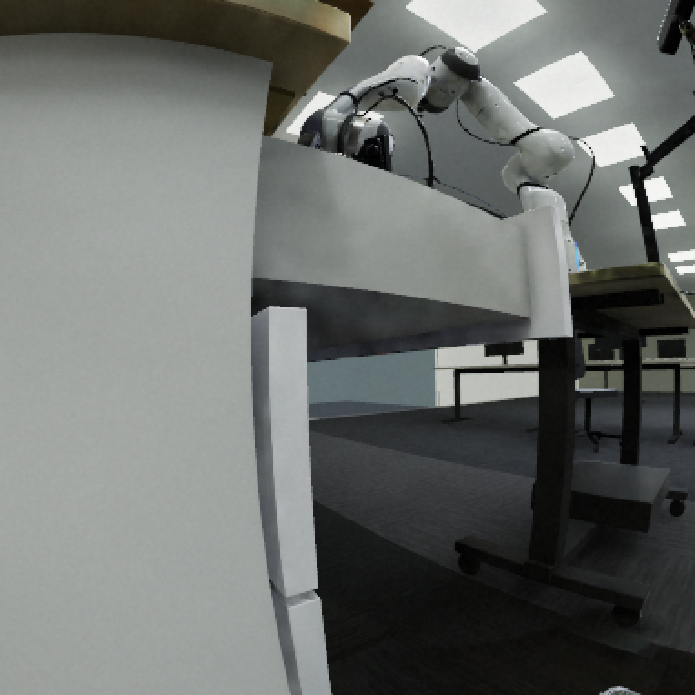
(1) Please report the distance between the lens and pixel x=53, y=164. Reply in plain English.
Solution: That's 11.6 centimetres.
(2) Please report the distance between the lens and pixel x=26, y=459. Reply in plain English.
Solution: That's 10.5 centimetres.
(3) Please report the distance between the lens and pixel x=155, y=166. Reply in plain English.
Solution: That's 14.1 centimetres.
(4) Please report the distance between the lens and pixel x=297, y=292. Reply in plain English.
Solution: That's 24.0 centimetres.
